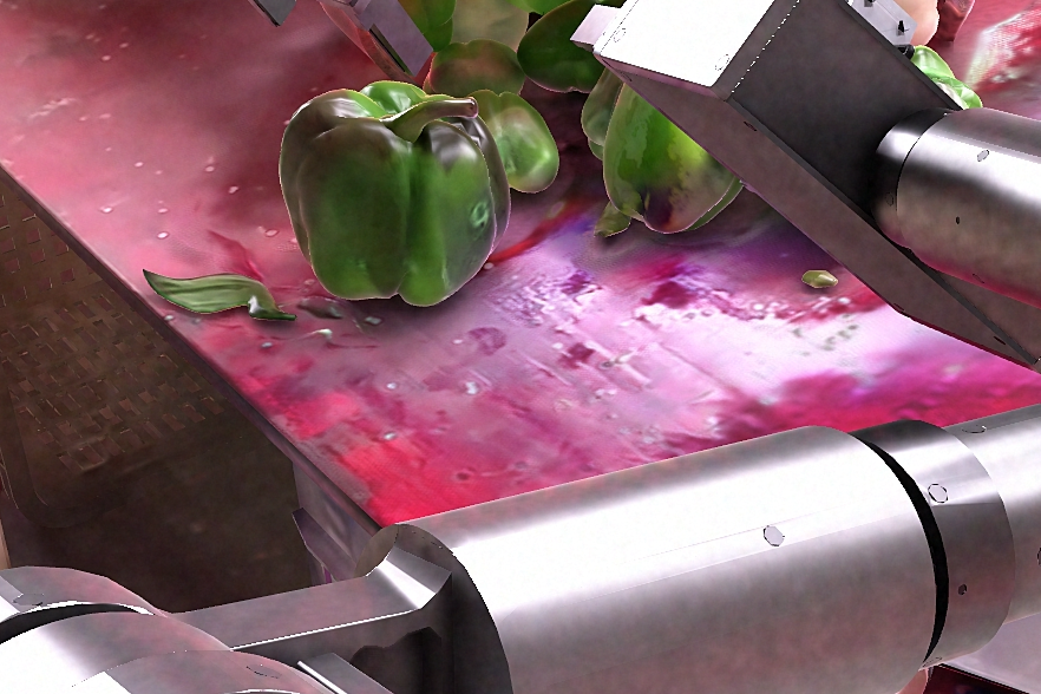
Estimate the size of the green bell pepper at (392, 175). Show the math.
Physical span ≈ 10.8 cm
Endpoints: (372, 82), (421, 305)
Span in the image = √((421 − 372)² + (305 − 82)²) = 228 px
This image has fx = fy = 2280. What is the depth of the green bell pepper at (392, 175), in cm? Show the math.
Distance from the camera = focal length × physical span ÷ span in the image = 2280 × 10.8 ÷ 228 = 108.0 cm
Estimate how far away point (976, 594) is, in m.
0.47
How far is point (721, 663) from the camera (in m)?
0.43
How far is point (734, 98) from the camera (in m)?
0.64
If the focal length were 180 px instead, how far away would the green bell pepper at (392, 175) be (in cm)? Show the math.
Distance from the camera = focal length × physical span ÷ span in the image = 180 × 10.8 ÷ 228 = 8.5 cm
